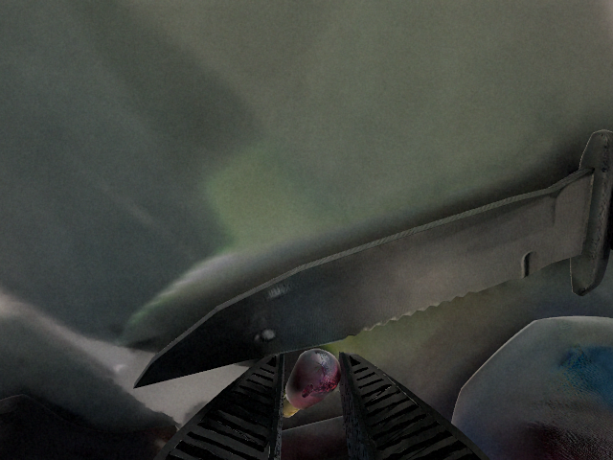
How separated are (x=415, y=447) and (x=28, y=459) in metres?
0.10

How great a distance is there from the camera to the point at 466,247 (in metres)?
0.12

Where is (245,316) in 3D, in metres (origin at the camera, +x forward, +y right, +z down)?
(0.116, -0.016, 0.023)

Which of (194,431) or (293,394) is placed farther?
(293,394)

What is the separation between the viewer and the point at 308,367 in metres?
0.12

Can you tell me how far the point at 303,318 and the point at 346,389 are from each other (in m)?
0.02

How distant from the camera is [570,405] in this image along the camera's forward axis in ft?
0.39

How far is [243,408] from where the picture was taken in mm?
111

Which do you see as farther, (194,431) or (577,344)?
(577,344)

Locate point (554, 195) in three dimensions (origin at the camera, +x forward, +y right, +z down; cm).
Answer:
(11.6, 6.3, -0.9)

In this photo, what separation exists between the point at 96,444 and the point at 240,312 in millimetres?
67

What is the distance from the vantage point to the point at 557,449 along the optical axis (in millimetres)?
116

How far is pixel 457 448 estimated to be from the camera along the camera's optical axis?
105mm

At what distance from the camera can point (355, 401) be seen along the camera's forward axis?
0.11 metres

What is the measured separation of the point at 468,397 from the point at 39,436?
0.13 metres

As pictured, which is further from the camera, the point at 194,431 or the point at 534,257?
the point at 534,257

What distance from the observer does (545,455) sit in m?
0.12
